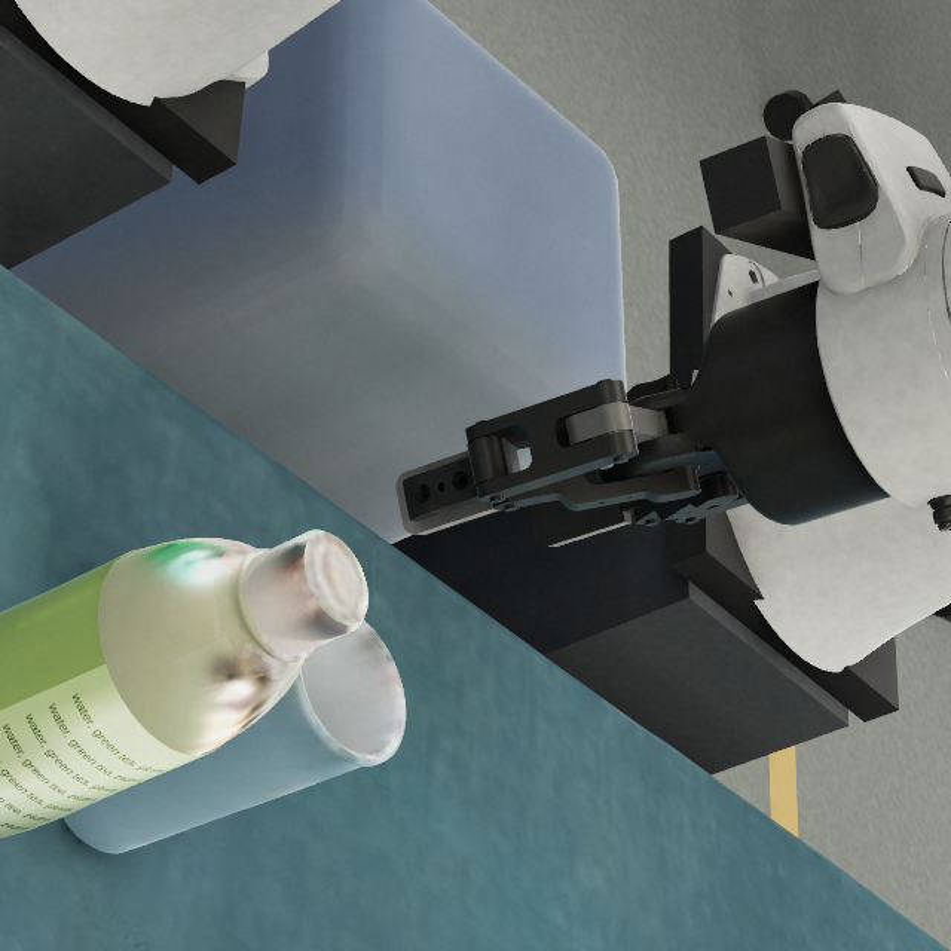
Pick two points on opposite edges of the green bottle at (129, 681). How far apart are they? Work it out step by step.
Real span: about 6.0 cm
Edge pixels: (82, 575), (169, 769)
Span in pixels = sqrt((169 - 82)^2 + (769 - 575)^2) = 213 px
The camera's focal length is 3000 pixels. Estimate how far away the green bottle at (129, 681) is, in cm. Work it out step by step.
Depth = focal length * real span / span in pixels = 3000 * 6.0 / 213 = 84.5 cm
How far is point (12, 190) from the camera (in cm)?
120.6
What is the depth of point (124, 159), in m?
1.188
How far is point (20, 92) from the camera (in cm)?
116.0
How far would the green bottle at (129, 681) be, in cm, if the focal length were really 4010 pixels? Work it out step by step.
Depth = focal length * real span / span in pixels = 4010 * 6.0 / 213 = 113.0 cm
